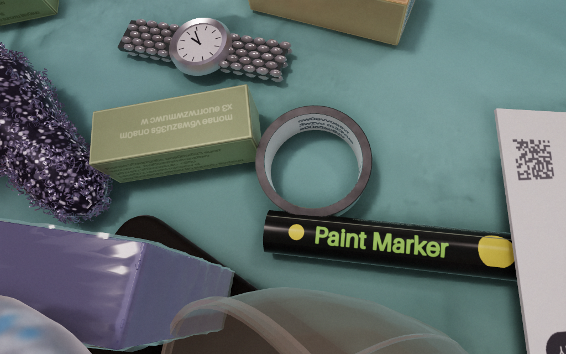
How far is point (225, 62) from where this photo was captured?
0.15 m

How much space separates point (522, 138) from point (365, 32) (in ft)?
0.24

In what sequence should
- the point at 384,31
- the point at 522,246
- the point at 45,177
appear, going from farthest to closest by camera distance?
1. the point at 384,31
2. the point at 45,177
3. the point at 522,246

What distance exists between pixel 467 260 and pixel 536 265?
0.02 metres

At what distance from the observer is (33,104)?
131 millimetres

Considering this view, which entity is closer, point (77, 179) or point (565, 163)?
point (565, 163)

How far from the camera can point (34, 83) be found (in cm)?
13.6

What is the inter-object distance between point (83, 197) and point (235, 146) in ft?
0.18

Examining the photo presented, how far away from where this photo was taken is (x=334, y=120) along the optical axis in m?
0.12

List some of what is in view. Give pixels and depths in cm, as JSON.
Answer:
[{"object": "dark ring", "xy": [293, 126], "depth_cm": 13.2}, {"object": "green carton", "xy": [153, 140], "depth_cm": 12.3}, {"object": "silver wristwatch", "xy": [204, 50], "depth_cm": 14.9}, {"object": "black marker", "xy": [496, 258], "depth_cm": 10.3}]

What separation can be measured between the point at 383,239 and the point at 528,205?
0.04 m

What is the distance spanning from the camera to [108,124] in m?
0.13

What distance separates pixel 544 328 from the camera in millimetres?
88

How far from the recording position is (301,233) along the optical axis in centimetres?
11.2

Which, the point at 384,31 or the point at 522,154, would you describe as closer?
the point at 522,154

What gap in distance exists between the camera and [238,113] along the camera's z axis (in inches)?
4.83

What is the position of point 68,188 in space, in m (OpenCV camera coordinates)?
(-0.073, 0.004, 0.122)

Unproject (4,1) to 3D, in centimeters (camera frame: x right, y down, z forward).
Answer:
(-12.9, -8.1, 16.7)
